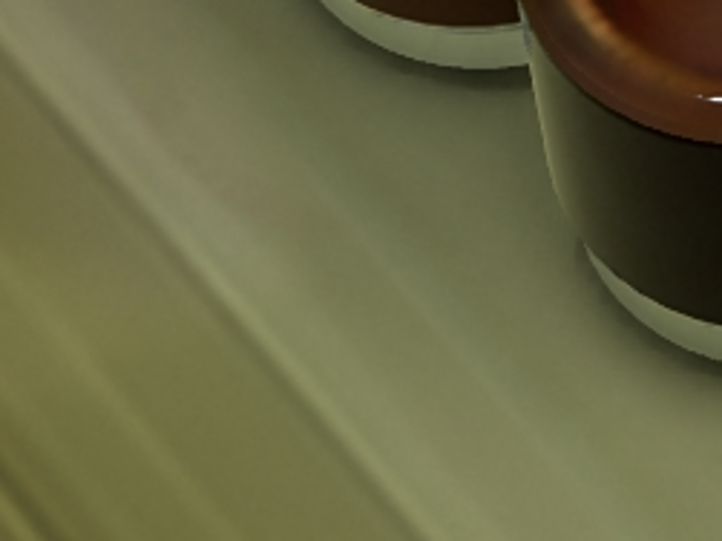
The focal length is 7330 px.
Prompt: What's the range from the camera to the spot at pixel [104, 519]? Tell me briefly.
Response: 95.4 cm or so.

Prompt: What's the depth to the spot at pixel [153, 536]? Tell me briefly.
Response: It's about 95.2 cm away.

Prompt: What distance is the spot at pixel [56, 188] from the camera at? Tell me briefly.
Response: Roughly 97.9 cm.

Prompt: Say how far the spot at pixel [21, 346] is from the spot at pixel [104, 519]. Tell me briefly.
Response: 2.9 cm

Prompt: The spot at pixel [533, 125] is how far from the camera? Tell me briefly.
Response: Around 97.7 cm.

Prompt: Could you check if the spot at pixel [21, 346] is closer to the camera than 50 cm?
Response: nope

Prompt: How far is the spot at pixel [257, 182] from where the picture was taken? Tell me briefly.
Response: Around 97.7 cm.

